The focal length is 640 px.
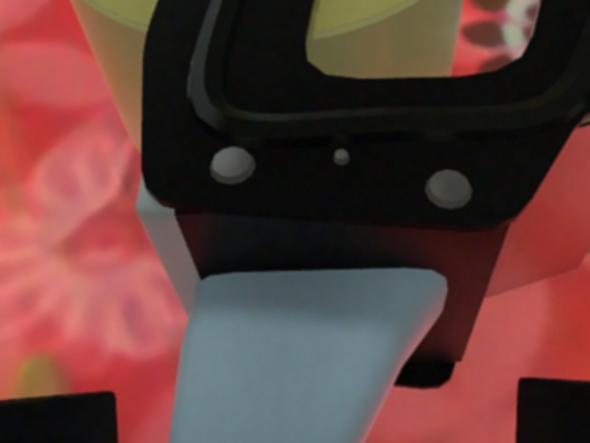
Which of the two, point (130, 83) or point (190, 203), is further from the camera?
point (130, 83)

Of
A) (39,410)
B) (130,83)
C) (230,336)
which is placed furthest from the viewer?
(130,83)

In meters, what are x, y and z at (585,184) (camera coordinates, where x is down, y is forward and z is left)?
(-0.008, 0.128, -0.061)

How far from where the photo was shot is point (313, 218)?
0.100 meters

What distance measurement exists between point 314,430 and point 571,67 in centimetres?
7.8

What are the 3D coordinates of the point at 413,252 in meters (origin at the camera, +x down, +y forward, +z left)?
(0.006, 0.112, -0.021)

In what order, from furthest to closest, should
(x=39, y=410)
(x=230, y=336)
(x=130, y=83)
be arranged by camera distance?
(x=130, y=83) → (x=230, y=336) → (x=39, y=410)

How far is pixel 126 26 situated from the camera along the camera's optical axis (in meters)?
0.140

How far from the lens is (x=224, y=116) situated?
109mm

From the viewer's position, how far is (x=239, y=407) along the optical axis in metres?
0.107

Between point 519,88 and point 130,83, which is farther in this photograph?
point 130,83

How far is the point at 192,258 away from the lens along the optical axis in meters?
0.115

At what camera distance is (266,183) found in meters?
0.103

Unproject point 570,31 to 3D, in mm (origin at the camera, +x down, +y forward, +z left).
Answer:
(-37, 119, -54)

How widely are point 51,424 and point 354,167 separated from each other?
60 millimetres

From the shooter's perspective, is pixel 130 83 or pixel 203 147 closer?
pixel 203 147

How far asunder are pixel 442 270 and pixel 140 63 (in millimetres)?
83

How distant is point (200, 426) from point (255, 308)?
2.2cm

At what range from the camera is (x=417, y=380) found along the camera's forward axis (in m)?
0.152

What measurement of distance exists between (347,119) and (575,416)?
2.25 inches

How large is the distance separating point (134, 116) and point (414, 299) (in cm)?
9.7

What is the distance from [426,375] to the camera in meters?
0.153

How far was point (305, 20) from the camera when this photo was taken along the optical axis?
126 millimetres
